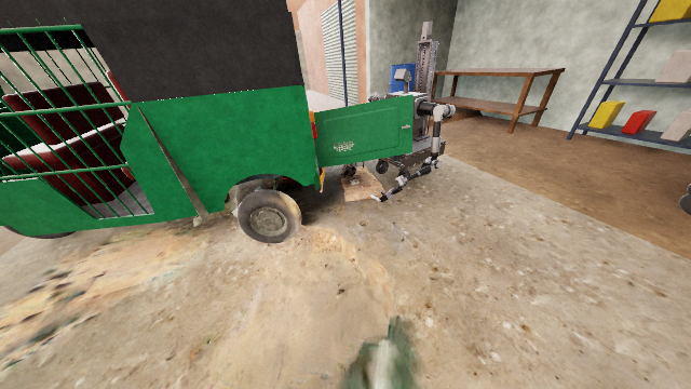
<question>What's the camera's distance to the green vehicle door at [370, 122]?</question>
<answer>around 1417 millimetres</answer>
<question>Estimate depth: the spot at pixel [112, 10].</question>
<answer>around 786 millimetres</answer>
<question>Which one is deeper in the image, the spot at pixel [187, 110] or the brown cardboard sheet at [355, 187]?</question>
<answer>the brown cardboard sheet at [355, 187]</answer>
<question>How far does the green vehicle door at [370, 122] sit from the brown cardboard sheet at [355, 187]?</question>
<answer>around 763 millimetres</answer>
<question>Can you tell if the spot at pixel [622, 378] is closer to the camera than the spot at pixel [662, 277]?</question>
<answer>yes</answer>
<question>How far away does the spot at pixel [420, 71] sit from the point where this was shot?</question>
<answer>around 1767 millimetres</answer>
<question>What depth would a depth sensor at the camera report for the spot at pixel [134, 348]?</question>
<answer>around 1036 millimetres</answer>
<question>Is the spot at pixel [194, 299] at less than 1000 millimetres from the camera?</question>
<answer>no</answer>
